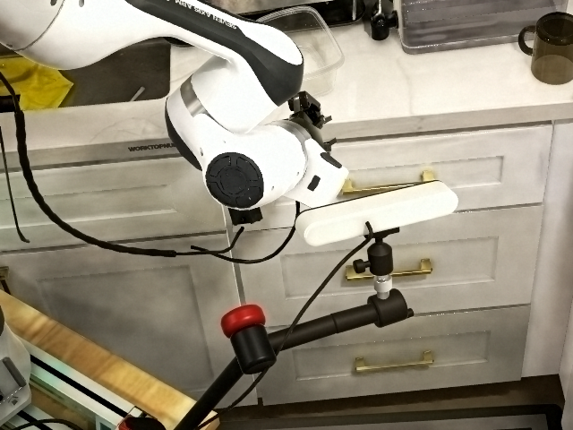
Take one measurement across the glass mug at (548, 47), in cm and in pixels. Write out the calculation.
Actual size ≈ 10.7 cm
Opposite edges: (544, 83), (553, 12)
Apparent size = sqrt((553 - 544)^2 + (83 - 12)^2) = 72 px
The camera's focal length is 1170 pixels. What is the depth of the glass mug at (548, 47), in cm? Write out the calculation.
Depth = focal length * actual size / apparent size = 1170 * 10.7 / 72 = 173.9 cm
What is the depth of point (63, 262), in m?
1.966
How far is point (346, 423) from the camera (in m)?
2.470
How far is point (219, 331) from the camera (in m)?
2.158
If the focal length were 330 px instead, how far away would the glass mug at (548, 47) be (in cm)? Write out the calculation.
Depth = focal length * actual size / apparent size = 330 * 10.7 / 72 = 49.0 cm
